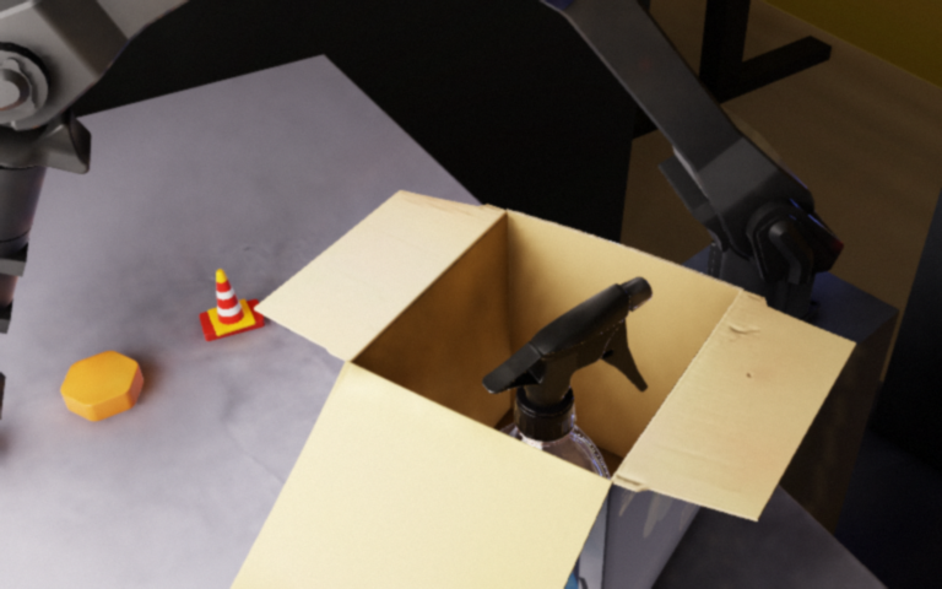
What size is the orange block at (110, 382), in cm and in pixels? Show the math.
Real span ≈ 5.1 cm
Edge pixels: (63, 399), (140, 372)
Apparent span = sqrt((140 - 63)^2 + (399 - 372)^2) = 82 px
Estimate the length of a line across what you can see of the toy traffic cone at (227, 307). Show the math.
Real span ≈ 4.1 cm
Edge pixels: (215, 277), (236, 329)
Apparent span = sqrt((236 - 215)^2 + (329 - 277)^2) = 56 px
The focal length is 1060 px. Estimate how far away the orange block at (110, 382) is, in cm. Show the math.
Distance = focal length * real span / apparent span = 1060 * 5.1 / 82 = 65.9 cm
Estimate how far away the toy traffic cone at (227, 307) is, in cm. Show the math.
Distance = focal length * real span / apparent span = 1060 * 4.1 / 56 = 77.6 cm
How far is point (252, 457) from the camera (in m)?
0.67
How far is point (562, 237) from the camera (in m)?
0.58
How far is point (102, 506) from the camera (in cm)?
64.2
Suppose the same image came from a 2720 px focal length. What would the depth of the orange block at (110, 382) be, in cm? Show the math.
Distance = focal length * real span / apparent span = 2720 * 5.1 / 82 = 169.2 cm
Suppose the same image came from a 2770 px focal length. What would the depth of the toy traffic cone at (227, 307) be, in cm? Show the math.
Distance = focal length * real span / apparent span = 2770 * 4.1 / 56 = 202.8 cm
